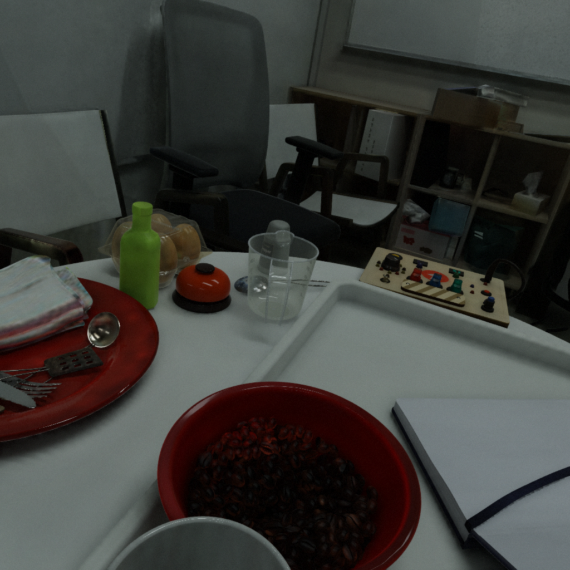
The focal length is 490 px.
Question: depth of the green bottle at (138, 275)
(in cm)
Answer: about 54.6 cm

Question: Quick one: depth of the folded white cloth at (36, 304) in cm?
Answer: about 48.5 cm

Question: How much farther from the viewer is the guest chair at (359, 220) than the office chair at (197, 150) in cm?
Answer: about 43.6 cm

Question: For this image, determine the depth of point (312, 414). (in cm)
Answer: about 37.8 cm

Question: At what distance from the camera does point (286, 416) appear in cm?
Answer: about 38.0 cm

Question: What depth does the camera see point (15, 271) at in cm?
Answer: about 51.4 cm

